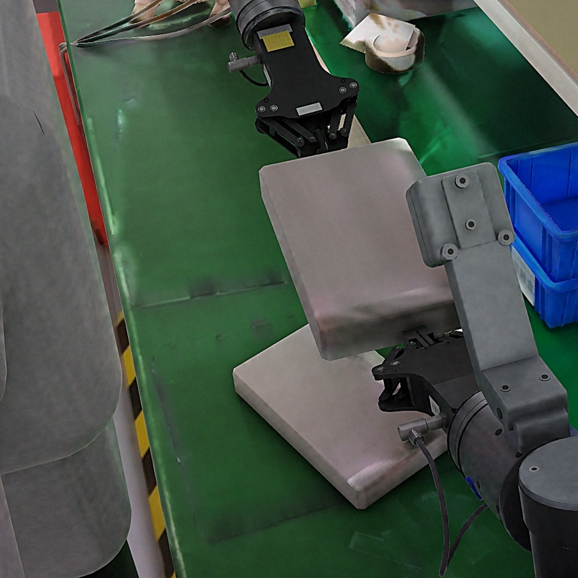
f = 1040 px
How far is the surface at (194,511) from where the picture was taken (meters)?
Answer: 0.898
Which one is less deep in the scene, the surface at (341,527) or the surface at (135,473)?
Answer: surface at (341,527)
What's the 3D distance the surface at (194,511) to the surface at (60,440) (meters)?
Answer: 0.385
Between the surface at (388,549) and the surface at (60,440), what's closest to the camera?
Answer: surface at (60,440)
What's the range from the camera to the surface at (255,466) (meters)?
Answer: 0.930
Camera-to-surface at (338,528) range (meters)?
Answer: 0.874
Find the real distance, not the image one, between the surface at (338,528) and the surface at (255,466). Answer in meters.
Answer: 0.100
